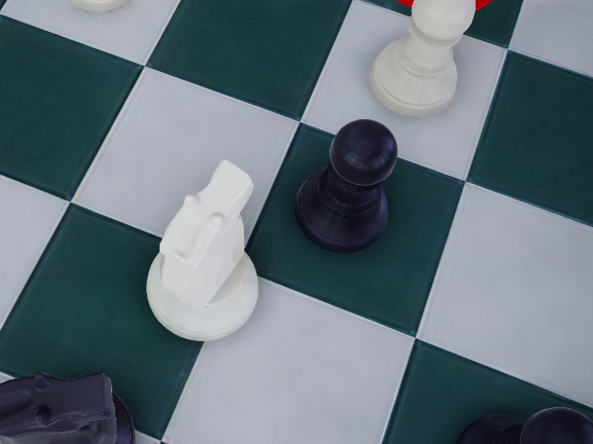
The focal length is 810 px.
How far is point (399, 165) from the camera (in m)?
0.180
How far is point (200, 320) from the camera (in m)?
0.158
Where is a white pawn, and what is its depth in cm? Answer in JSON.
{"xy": [405, 66], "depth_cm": 17.7}
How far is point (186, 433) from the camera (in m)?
0.155
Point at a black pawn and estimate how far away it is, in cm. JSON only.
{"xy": [345, 189], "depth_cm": 15.5}
